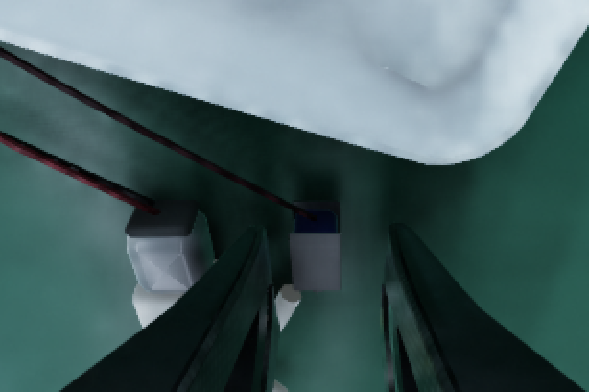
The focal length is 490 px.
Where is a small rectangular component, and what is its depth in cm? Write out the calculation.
Pixel: (306, 250)
Edge pixels: (314, 200), (314, 292)
Size in the image = 292 - 200 = 92 px
Actual size ≈ 1.9 cm
Depth = focal length · actual size / size in the image = 490 · 1.9 / 92 = 10.1 cm
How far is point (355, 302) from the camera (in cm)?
12.1
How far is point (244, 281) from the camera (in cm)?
7.5
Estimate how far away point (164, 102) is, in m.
0.09
